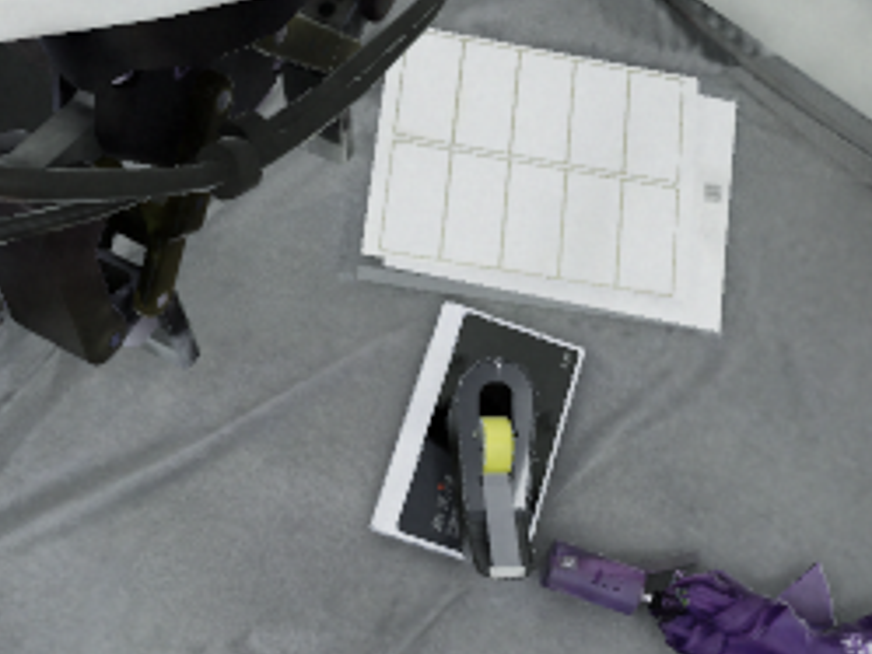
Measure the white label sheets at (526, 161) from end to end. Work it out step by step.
Real span ≈ 27.8 cm
Endpoints: (378, 138), (693, 187)
Span in the image = √((693 − 378)² + (187 − 138)²) = 319 px
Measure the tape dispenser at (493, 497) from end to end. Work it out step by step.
Real span ≈ 16.1 cm
Endpoints: (493, 357), (493, 580)
Span in the image = 580 − 357 = 223 px
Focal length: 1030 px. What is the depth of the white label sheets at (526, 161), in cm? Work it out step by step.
Distance = focal length × real span / span in the image = 1030 × 27.8 / 319 = 89.8 cm
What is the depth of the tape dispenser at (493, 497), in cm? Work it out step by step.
Distance = focal length × real span / span in the image = 1030 × 16.1 / 223 = 74.4 cm
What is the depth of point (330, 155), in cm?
35.3
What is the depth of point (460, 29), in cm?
91.0
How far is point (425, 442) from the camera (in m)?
0.801
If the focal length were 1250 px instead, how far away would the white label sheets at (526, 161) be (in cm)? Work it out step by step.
Distance = focal length × real span / span in the image = 1250 × 27.8 / 319 = 108.9 cm
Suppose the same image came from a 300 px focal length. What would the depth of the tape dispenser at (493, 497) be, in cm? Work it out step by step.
Distance = focal length × real span / span in the image = 300 × 16.1 / 223 = 21.7 cm
